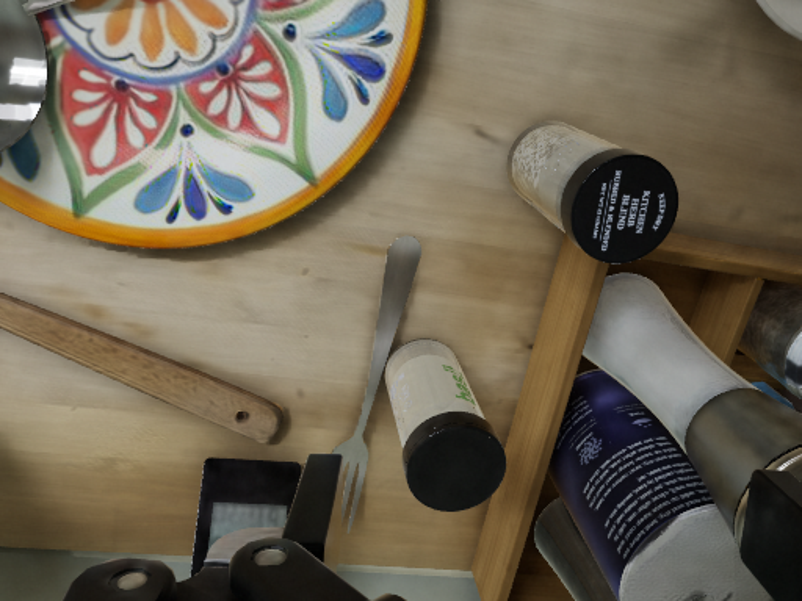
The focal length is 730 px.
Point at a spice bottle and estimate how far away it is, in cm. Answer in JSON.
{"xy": [434, 368], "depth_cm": 40.7}
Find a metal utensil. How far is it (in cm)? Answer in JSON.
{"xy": [406, 244], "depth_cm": 41.9}
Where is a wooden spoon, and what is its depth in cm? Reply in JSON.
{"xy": [205, 398], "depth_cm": 42.9}
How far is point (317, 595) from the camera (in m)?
0.098
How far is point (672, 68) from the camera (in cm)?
40.5
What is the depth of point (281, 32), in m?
0.364
